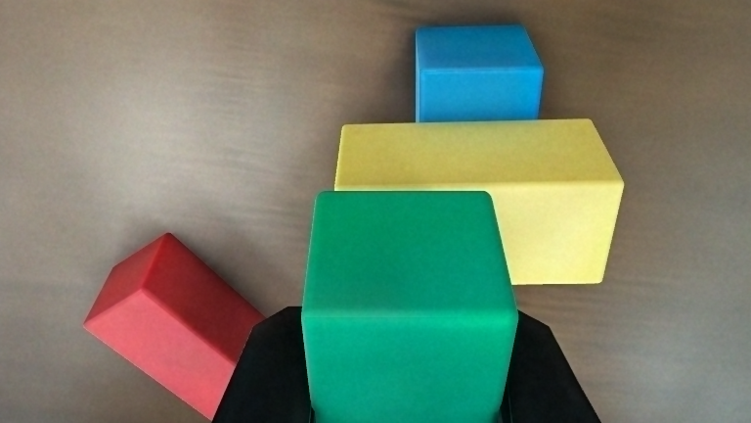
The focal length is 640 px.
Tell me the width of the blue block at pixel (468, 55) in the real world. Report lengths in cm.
around 3.0 cm
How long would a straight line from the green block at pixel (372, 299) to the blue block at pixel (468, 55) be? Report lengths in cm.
around 8.9 cm
